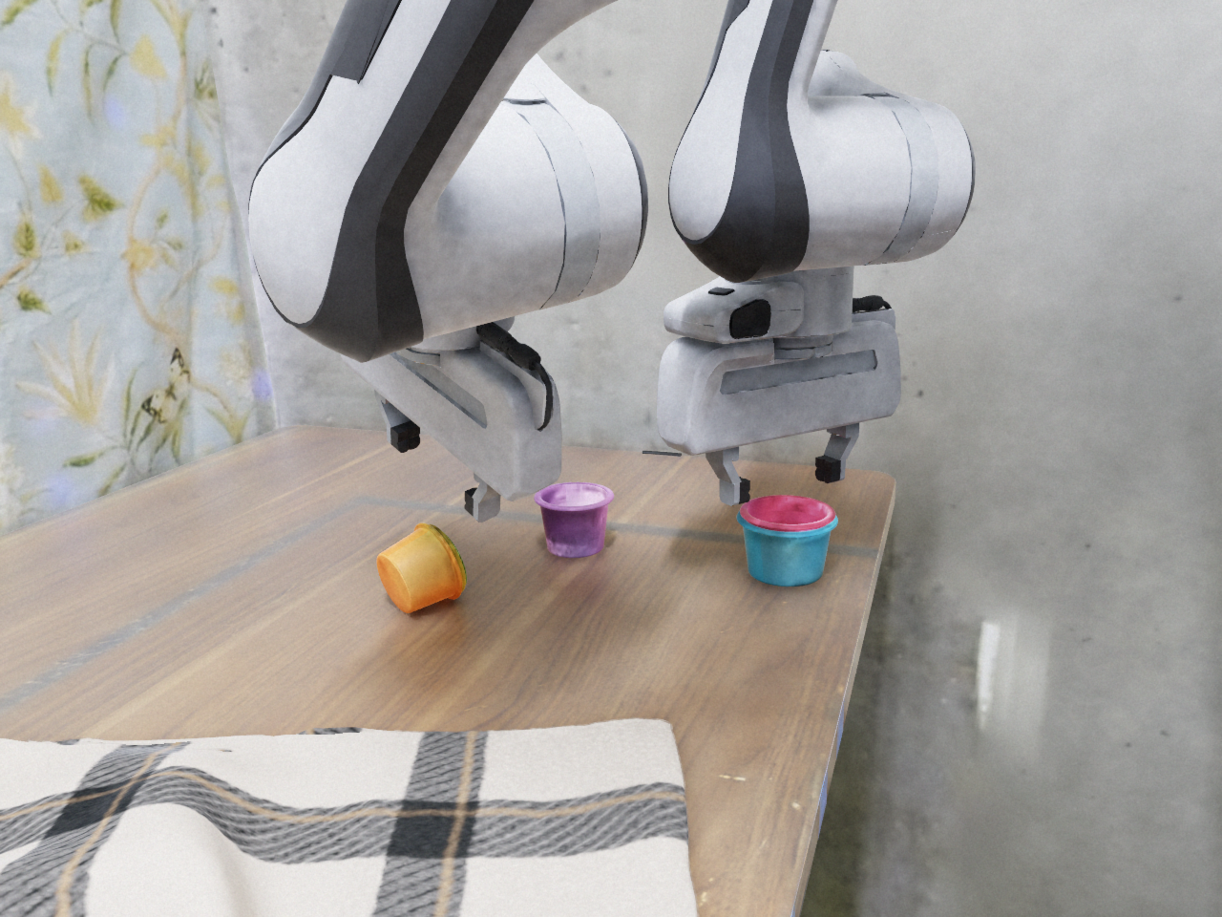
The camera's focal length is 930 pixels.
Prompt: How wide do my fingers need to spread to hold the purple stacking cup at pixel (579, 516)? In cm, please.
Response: I'd estimate 5.2 cm.

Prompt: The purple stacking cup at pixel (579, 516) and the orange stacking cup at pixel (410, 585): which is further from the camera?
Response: the purple stacking cup

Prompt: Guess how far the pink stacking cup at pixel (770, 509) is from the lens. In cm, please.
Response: The camera is 73.1 cm from the pink stacking cup at pixel (770, 509).

